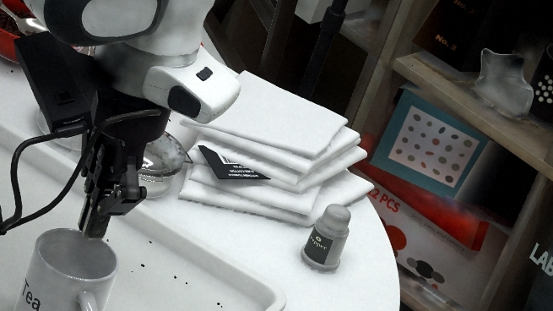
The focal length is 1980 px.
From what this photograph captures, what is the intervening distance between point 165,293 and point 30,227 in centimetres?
15.6

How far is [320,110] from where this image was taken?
90.53 inches

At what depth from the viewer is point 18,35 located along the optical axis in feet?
7.661

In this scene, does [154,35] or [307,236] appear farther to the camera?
[307,236]

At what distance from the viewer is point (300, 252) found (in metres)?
2.166

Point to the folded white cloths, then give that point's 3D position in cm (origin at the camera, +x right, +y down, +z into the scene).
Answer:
(271,122), at (-0.6, -3.7, 224.4)

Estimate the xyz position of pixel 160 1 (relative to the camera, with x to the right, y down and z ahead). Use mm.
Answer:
(-97, -129, 1654)

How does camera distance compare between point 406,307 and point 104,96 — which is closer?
point 104,96

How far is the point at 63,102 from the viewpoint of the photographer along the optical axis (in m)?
1.687

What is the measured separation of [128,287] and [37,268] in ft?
0.610

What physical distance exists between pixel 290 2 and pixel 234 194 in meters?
0.911

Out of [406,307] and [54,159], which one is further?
[406,307]

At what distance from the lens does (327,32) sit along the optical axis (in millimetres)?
3041

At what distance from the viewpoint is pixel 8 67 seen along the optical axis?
2308mm

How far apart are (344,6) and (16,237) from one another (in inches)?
44.02

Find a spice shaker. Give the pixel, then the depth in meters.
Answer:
[328, 248], 2.142 meters

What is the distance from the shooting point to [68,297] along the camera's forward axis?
1.833 metres

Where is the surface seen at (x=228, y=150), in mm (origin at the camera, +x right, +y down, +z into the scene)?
(-54, -6, 2222)

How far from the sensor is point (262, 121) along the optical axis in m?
2.244
